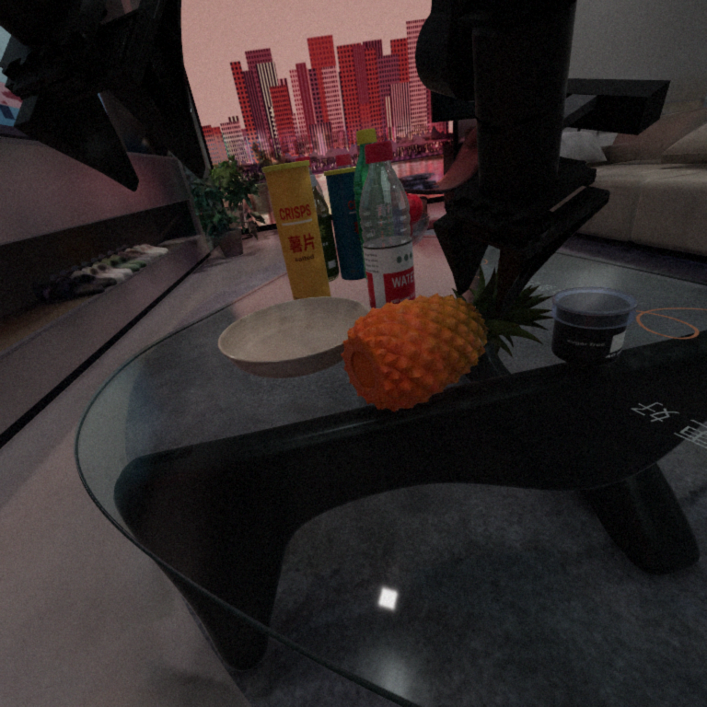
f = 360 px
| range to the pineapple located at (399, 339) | 10.9 inches |
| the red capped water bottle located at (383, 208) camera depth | 16.2 inches |
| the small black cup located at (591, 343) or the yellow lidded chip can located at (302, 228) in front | the small black cup |
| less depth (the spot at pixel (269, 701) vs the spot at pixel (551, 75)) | the spot at pixel (551, 75) |
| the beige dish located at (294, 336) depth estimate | 19.7 inches |
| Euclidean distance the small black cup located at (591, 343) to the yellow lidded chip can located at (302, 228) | 16.0 inches |
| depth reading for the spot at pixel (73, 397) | 50.0 inches |
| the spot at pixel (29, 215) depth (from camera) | 51.8 inches |
